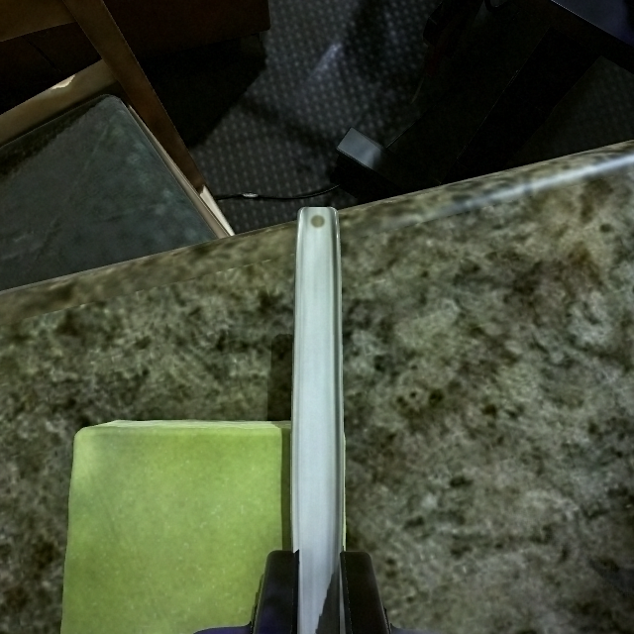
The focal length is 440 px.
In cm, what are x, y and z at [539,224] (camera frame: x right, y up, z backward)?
(7.0, 2.9, -14.0)

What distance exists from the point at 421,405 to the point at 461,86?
1291 millimetres

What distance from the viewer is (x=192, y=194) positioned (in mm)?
540

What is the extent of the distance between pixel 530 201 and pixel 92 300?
0.463 ft

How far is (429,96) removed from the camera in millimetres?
1187

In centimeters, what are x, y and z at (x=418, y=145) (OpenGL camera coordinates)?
(26.9, 45.5, -116.9)

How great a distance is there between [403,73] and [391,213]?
4.079ft

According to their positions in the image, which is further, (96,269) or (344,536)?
(96,269)

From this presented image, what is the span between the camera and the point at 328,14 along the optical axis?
4.000 ft

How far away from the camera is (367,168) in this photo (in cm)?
106.2

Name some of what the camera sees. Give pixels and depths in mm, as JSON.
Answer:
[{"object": "white utensil", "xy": [315, 397], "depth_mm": 101}]

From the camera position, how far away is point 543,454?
13.1cm

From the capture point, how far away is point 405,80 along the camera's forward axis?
1193 millimetres

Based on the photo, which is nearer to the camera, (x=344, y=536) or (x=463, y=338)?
(x=344, y=536)

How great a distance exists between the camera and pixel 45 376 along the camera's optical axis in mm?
134

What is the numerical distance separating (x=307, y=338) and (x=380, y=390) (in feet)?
0.14

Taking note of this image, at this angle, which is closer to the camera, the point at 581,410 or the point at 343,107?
the point at 581,410

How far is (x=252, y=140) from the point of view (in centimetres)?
117.1
